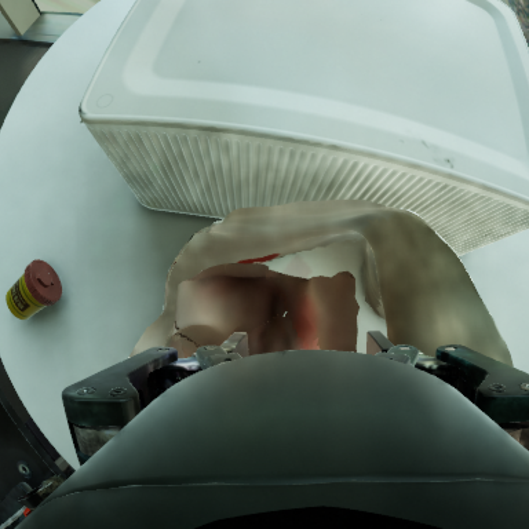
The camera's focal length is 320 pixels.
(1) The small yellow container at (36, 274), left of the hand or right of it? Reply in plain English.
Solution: From the hand's current position, the small yellow container at (36, 274) is to the left.
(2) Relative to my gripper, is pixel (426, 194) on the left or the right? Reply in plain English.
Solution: Relative to my fingers, pixel (426, 194) is on my right.
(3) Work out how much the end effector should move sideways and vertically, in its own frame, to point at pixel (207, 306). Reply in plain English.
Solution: In the gripper's frame, pointing the fingers straight at pixel (207, 306) calls for a shift of 6.6 cm left and 1.9 cm up.
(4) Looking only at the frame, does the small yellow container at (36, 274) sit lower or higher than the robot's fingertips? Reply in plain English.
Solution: The small yellow container at (36, 274) is higher in the frame.
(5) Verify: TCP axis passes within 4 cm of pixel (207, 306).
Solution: no
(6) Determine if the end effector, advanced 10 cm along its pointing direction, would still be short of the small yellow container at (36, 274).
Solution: no
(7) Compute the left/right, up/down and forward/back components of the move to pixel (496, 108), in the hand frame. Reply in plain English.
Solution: The three-part move needed to put the fingertips on pixel (496, 108) is 14.8 cm right, 16.9 cm up and 2.9 cm forward.
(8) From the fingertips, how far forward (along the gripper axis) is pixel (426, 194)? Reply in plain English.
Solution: In the pointing direction, the distance still to close between the jaws and pixel (426, 194) is 3.4 cm.
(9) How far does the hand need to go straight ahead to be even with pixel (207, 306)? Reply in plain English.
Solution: In the gripper's forward direction, the gap from the tips to pixel (207, 306) measures 3.0 cm.
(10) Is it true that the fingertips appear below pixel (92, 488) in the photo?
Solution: No.
